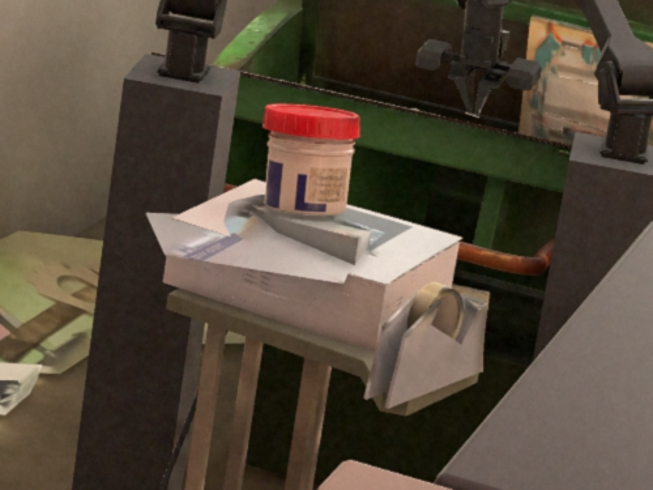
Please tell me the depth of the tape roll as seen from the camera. 3.05 m
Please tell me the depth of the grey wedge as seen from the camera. 3.21 m
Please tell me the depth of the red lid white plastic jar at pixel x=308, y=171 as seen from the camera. 3.29 m
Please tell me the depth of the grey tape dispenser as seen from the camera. 3.01 m
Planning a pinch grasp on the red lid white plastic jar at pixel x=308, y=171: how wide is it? 0.11 m
